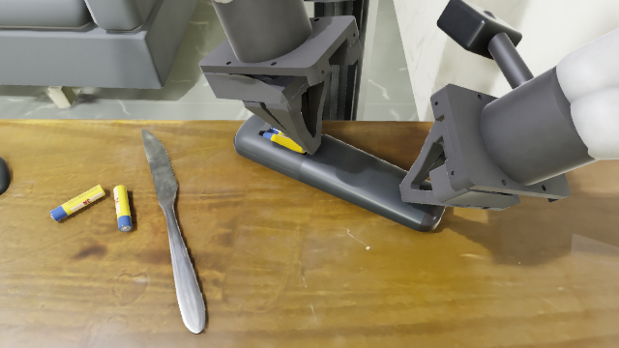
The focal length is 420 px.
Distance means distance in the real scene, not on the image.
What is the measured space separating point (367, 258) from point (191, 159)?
0.612ft

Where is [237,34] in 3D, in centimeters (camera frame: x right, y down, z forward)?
(-4.6, -8.9, 26.8)

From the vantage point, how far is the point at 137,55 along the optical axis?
53.60 inches

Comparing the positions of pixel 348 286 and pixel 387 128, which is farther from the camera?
pixel 387 128

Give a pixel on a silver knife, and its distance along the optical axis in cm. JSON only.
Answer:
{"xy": [189, 296], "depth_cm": 31.1}

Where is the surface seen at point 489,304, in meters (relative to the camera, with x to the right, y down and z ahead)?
(0.132, 0.096, 0.310)

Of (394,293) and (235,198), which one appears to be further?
(235,198)

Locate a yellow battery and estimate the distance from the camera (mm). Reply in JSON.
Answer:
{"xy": [57, 214], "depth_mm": 351}

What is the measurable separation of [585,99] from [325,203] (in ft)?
0.68

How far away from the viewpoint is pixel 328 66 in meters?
0.27

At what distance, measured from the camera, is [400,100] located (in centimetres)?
156.0

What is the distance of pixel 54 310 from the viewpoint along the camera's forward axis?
1.016 ft

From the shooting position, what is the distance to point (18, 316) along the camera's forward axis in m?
0.31

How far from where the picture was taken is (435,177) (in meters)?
0.25

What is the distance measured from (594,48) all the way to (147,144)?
0.36 metres

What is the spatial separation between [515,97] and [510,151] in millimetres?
31

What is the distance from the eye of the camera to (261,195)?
1.218 feet

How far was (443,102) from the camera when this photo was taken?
25.0 cm
